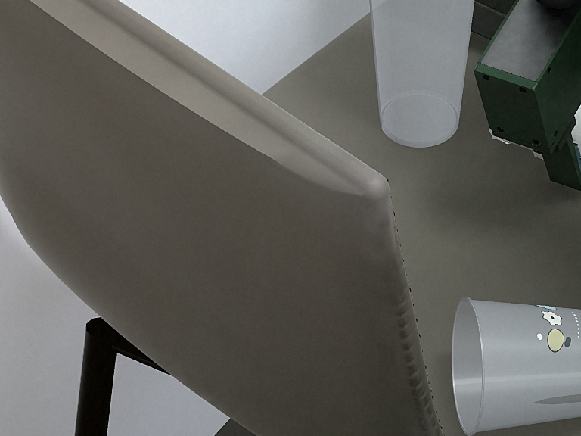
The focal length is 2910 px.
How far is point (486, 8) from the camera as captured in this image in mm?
2029

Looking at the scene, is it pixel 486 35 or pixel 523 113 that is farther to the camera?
pixel 486 35

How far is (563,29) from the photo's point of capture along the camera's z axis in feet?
5.84

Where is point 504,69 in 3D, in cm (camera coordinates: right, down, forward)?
(13.1, -9.1, 177.4)

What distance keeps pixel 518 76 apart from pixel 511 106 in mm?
29

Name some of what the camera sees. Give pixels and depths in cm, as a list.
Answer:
- plain frosted plastic cup [408,111]: 193.1 cm

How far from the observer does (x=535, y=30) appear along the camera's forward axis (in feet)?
5.86

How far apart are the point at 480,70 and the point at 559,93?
0.182ft

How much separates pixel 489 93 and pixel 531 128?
3.5 centimetres

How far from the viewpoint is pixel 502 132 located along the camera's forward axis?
1.83 m

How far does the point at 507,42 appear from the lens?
5.858 ft

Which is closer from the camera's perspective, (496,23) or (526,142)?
(526,142)

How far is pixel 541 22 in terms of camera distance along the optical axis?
5.867 feet

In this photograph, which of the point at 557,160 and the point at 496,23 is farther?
the point at 496,23

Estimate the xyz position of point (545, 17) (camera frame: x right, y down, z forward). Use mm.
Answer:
(157, -123, 1789)

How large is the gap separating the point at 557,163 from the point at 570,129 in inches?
2.27

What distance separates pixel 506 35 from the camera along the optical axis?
178.9 centimetres

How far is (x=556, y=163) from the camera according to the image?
1894mm
